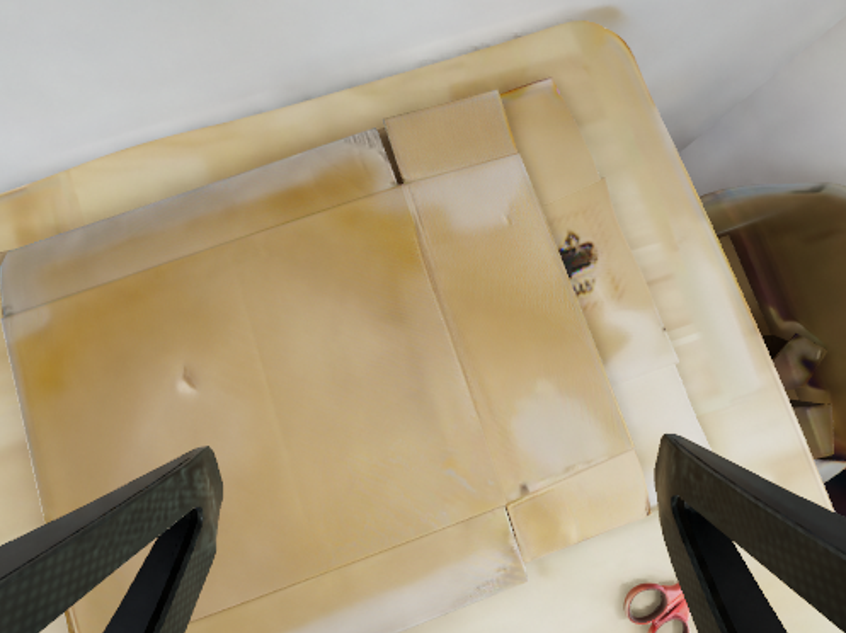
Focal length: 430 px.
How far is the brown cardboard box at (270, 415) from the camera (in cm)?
35.3
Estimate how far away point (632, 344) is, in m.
0.385
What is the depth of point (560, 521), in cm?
34.9
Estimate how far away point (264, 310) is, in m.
0.359
